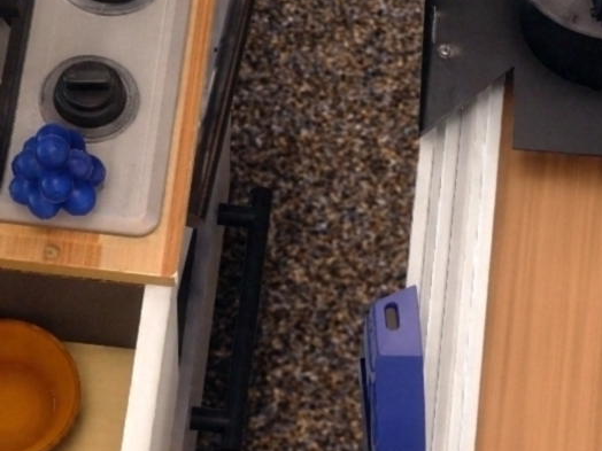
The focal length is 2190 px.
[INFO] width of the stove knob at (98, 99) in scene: 4 cm
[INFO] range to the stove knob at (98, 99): 107 cm
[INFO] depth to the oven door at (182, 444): 140 cm
